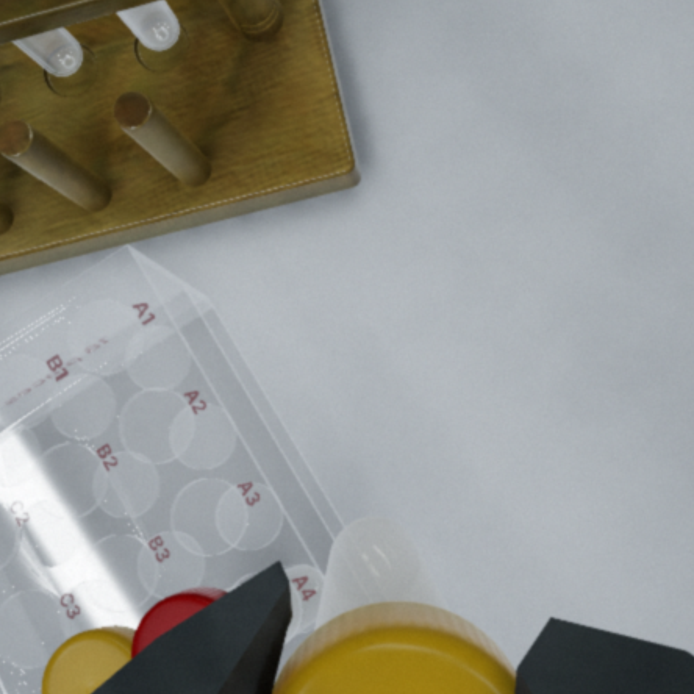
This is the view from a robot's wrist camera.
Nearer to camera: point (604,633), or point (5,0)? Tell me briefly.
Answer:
Point (604,633), I think.
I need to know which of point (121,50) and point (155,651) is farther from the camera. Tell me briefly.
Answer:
Point (121,50) sits farther back.
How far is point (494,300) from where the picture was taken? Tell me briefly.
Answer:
The depth is 33.6 cm.
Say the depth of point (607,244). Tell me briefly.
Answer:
Estimated at 33.3 cm.
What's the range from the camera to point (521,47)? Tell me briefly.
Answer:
Close to 34.4 cm.
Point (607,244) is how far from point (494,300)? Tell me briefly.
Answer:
Approximately 3.5 cm.
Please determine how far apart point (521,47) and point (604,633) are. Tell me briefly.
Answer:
Around 28.1 cm, point to point.
